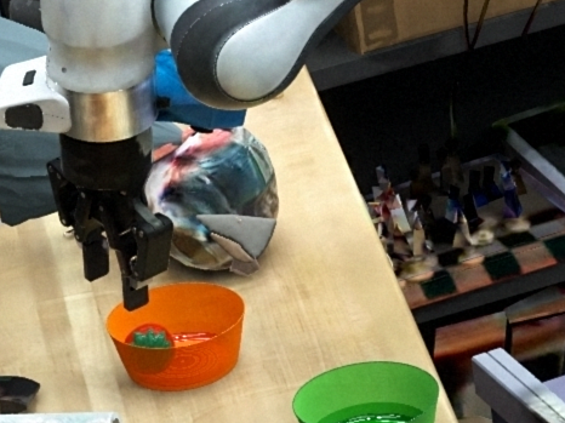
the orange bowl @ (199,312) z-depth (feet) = 11.4
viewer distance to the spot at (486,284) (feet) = 15.7
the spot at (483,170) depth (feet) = 16.5
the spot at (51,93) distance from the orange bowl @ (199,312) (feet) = 1.2
